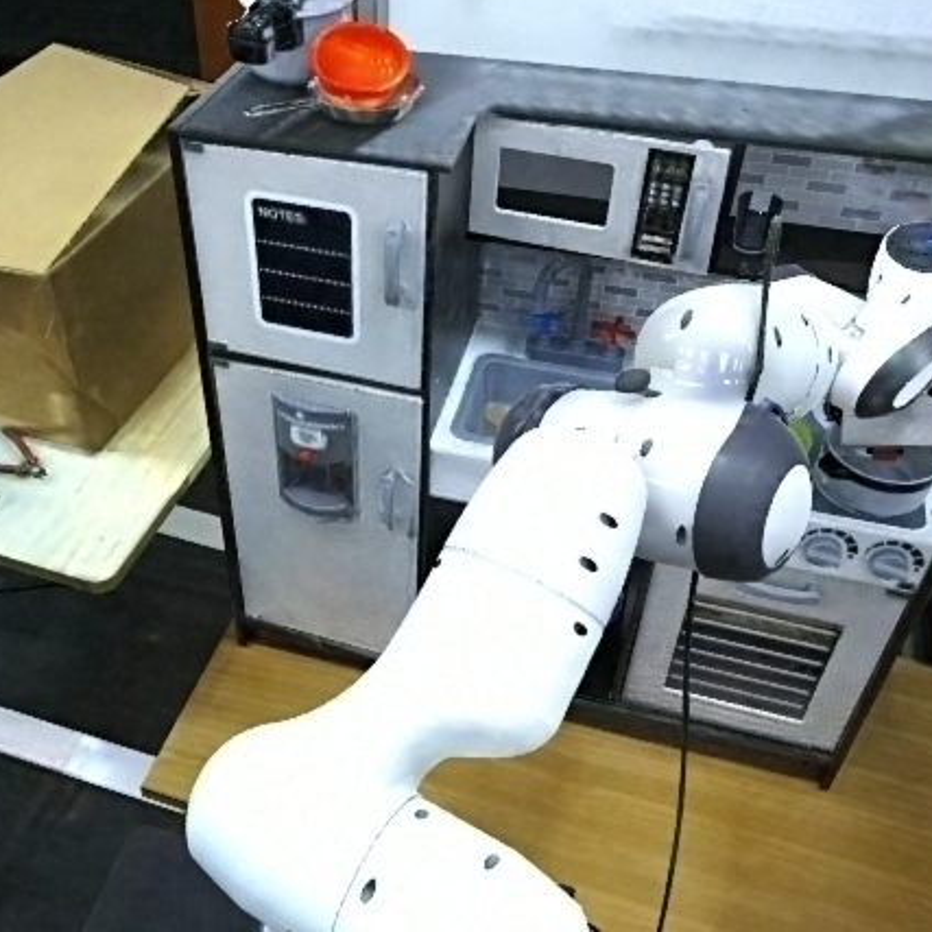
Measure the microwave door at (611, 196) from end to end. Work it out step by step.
Real size ≈ 27.7 cm
Edge pixels: (471, 175), (717, 212)
Size in pixels = √((717 - 471)² + (212 - 175)²) = 249 px
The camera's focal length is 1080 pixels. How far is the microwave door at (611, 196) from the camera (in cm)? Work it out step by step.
Distance from the camera = focal length · real size / size in pixels = 1080 · 27.7 / 249 = 120.1 cm
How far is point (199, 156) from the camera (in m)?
1.185
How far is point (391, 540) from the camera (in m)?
1.475
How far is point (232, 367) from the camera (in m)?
1.372
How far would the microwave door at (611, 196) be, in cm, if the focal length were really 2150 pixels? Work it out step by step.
Distance from the camera = focal length · real size / size in pixels = 2150 · 27.7 / 249 = 239.2 cm
